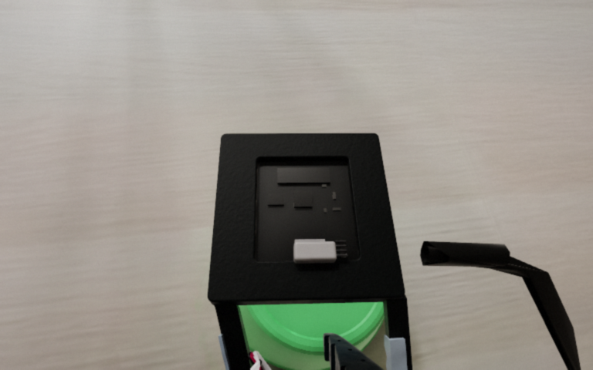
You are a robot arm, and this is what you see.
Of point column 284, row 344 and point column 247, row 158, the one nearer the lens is point column 247, row 158.
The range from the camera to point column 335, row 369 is 15.5 cm.
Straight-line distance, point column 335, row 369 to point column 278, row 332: 4.9 cm.
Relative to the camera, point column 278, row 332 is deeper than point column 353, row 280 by 10.6 cm.
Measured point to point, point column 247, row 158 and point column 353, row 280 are 4.5 cm apart.
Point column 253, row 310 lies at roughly 20.0 cm from the camera.
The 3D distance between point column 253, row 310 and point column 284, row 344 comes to 2.4 cm.
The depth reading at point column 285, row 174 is 10.6 cm.
